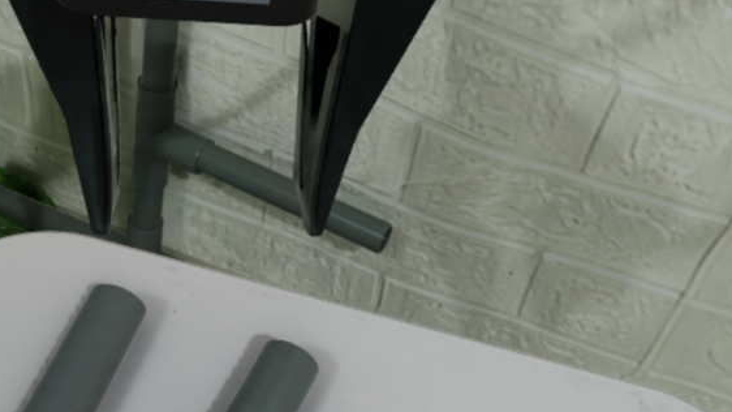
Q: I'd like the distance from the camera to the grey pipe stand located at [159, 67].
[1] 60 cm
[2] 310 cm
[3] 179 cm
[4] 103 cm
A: 1
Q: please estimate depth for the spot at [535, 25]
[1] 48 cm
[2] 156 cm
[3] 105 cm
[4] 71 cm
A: 1
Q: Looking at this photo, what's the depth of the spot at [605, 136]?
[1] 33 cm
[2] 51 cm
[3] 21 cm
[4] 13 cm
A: 2
